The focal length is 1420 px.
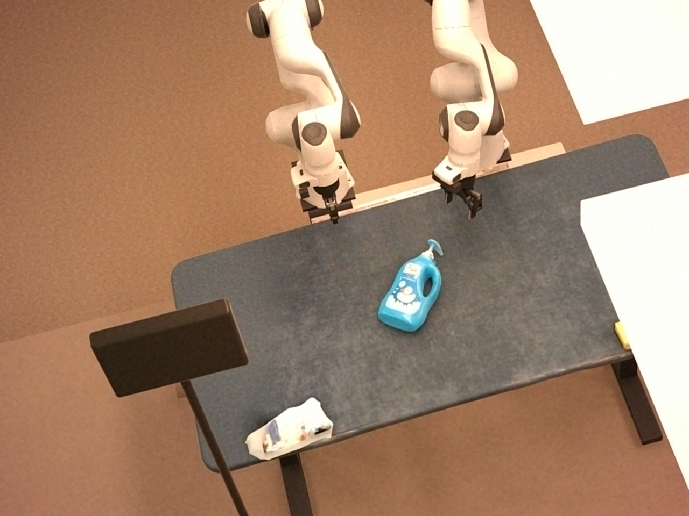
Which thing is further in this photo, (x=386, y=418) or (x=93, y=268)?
(x=93, y=268)

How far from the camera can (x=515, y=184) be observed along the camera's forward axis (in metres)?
4.36

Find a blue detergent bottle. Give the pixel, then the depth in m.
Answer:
[410,313], 4.049 m

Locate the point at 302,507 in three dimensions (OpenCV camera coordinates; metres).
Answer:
(-0.135, 0.811, 4.603)

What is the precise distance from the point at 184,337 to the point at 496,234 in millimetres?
1694

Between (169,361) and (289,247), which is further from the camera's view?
(289,247)

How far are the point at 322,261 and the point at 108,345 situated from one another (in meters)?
1.61

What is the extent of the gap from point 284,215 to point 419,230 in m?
1.16

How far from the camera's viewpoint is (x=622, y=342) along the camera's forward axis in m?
3.97

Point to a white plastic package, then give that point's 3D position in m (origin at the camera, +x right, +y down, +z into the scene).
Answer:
(287, 436), at (-0.157, 0.493, 3.910)

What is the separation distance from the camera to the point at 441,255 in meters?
4.24

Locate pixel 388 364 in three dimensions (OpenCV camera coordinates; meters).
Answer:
(0.125, 0.304, 4.039)

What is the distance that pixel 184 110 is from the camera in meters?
5.76

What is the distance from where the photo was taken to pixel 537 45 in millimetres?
5703

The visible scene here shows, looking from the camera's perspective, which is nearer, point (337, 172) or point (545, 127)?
point (337, 172)

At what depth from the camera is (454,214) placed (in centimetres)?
432.3

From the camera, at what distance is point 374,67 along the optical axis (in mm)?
5755

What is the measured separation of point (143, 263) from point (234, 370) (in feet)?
4.38

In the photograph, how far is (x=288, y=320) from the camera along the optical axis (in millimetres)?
4176
